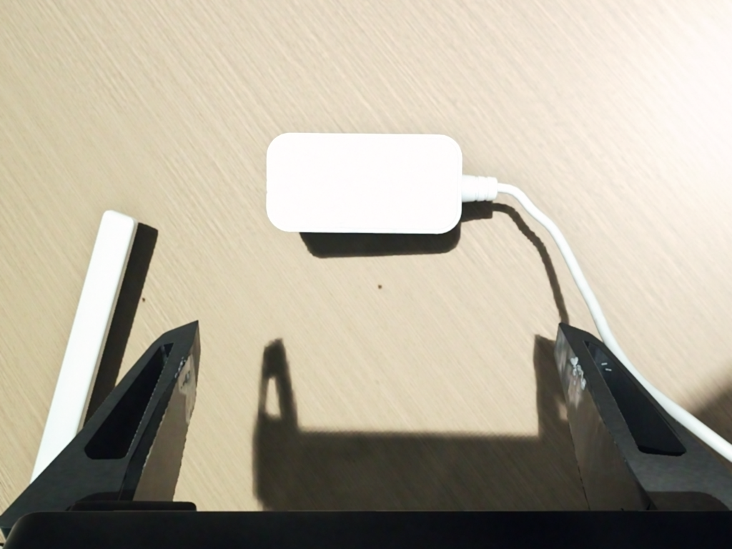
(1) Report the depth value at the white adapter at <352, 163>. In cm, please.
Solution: The camera sees the white adapter at <352, 163> at a depth of 20.9cm.
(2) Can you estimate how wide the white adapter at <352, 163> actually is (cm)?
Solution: To fit around the white adapter at <352, 163>, the fingers should spread 2.8cm.
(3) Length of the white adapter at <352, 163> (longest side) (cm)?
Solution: The longest side of the white adapter at <352, 163> is approximately 6.6cm.
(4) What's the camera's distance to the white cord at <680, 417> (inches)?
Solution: The z-distance from the camera to the white cord at <680, 417> is 6.0in.
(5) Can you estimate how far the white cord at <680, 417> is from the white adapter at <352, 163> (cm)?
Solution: The direct distance between the white adapter at <352, 163> and the white cord at <680, 417> works out to 10.8cm.
